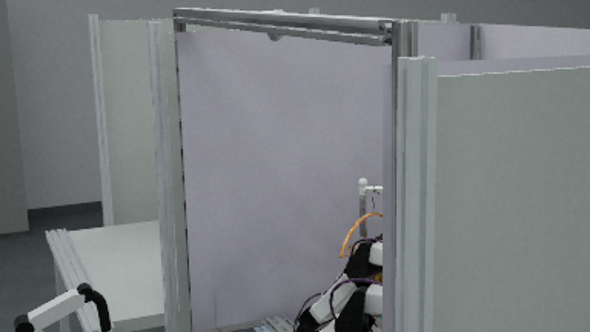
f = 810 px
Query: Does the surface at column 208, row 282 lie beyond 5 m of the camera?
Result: No
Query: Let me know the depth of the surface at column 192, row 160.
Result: 2.45 m
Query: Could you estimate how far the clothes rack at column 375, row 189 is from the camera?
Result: 2.52 m
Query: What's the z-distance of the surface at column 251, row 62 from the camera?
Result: 2.46 m
